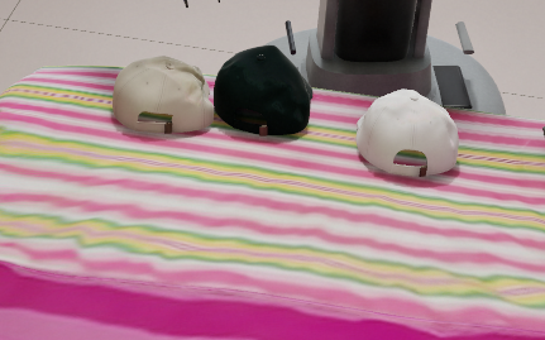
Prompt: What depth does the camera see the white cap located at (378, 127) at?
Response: Estimated at 14 ft.

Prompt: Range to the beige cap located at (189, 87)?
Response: Its depth is about 15 ft.

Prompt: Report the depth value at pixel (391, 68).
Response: It's about 17 ft away.

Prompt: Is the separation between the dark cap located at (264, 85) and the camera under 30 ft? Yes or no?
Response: Yes

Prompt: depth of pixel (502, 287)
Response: Looks like 13 ft.

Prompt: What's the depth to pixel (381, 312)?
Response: It's about 13 ft away.

